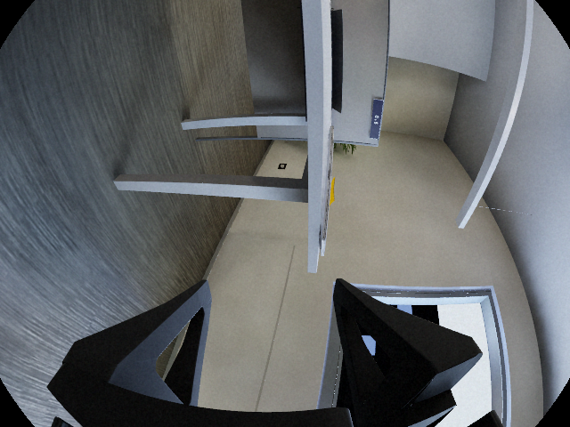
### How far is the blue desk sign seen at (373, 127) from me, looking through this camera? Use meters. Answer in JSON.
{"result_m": 1.065}

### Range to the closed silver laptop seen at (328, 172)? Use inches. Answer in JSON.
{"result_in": 20.9}

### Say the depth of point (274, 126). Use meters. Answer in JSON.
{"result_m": 1.200}

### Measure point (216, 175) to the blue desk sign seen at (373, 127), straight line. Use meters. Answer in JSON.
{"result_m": 0.841}

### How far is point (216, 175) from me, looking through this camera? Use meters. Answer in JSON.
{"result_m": 0.696}

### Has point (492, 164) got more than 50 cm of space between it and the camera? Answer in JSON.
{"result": true}

